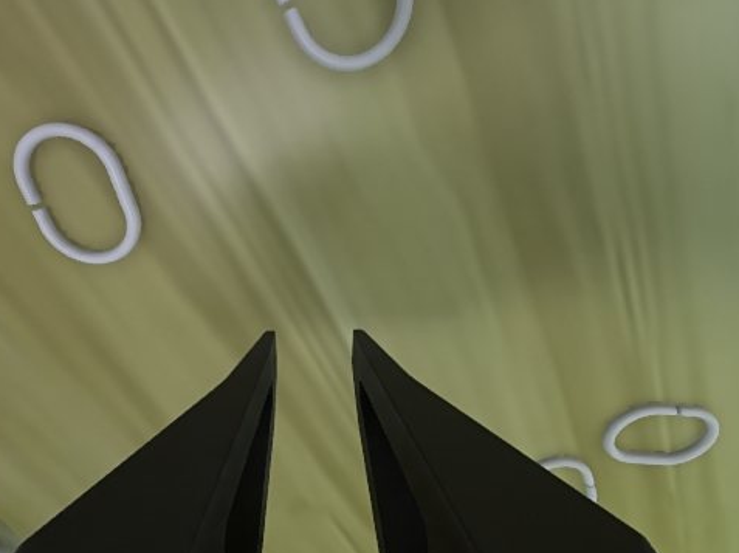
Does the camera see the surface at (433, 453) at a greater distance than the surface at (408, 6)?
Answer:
No.
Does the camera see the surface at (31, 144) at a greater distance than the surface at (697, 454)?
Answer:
No.
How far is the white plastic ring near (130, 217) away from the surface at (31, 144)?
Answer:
4.1 cm.
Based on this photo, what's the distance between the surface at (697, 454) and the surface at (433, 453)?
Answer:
24.0 cm.
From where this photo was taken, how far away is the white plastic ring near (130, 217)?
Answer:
11.5 cm.
